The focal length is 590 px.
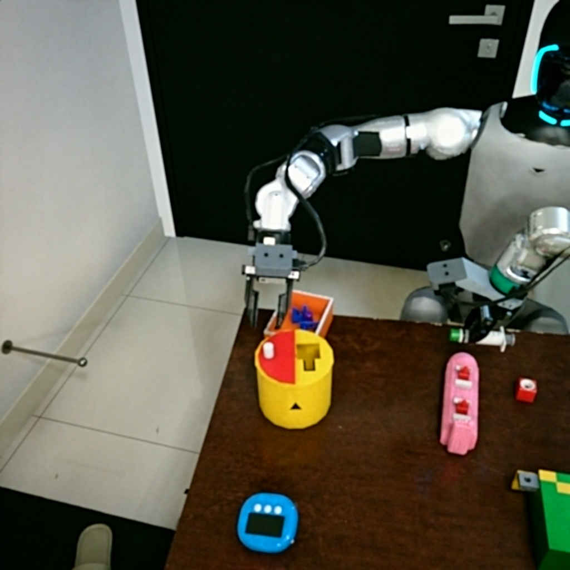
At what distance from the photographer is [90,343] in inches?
82.95

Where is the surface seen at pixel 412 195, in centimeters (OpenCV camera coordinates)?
(47.0, -33.1, 217.5)

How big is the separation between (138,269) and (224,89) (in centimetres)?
80.2

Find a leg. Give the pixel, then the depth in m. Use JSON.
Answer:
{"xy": [454, 423], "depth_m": 0.827}

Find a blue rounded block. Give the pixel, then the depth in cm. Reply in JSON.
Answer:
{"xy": [273, 532], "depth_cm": 75.2}

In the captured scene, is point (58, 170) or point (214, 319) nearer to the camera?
point (58, 170)

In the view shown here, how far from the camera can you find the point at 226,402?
95.3cm

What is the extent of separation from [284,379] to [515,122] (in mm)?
527

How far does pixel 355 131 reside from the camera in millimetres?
952

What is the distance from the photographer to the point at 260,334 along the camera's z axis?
3.517 ft

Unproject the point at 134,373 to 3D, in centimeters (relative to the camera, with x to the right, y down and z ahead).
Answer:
(-50.7, 29.9, 199.0)

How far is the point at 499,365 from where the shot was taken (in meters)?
1.001

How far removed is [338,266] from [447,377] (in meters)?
1.491

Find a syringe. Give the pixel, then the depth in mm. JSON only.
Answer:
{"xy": [500, 341], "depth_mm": 916}

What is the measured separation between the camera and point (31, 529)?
1.567 meters

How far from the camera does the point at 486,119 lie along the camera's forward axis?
3.131 feet

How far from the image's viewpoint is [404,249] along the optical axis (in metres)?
2.334

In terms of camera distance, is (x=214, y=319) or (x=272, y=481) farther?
(x=214, y=319)

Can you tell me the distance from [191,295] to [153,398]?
51.4 cm

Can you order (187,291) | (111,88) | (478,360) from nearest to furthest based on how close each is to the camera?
(478,360) → (111,88) → (187,291)
